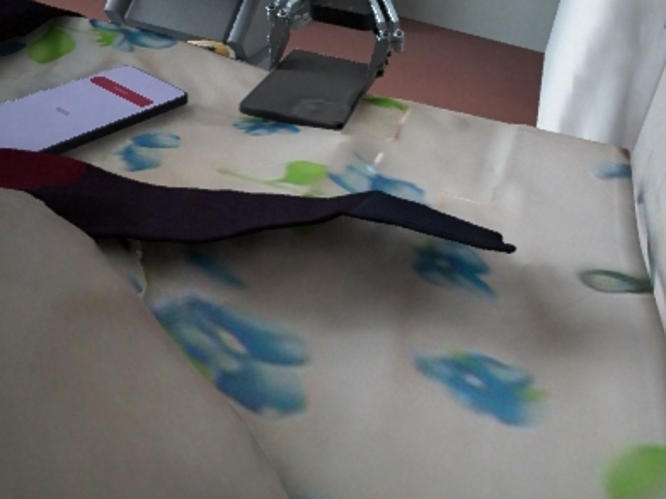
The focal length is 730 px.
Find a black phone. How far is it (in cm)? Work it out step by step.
Location: (287, 86)
Endpoints: (260, 80), (360, 100)
Size in pixels = sqrt((360 - 260)^2 + (100 - 80)^2) = 102 px
Physical size: about 9.0 cm
Depth = focal length * physical size / size in pixels = 730 * 9.0 / 102 = 64.4 cm
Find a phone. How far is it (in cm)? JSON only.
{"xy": [16, 121], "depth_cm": 52.6}
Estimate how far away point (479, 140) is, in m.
0.64
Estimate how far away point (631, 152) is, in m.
0.65
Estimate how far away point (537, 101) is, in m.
2.25
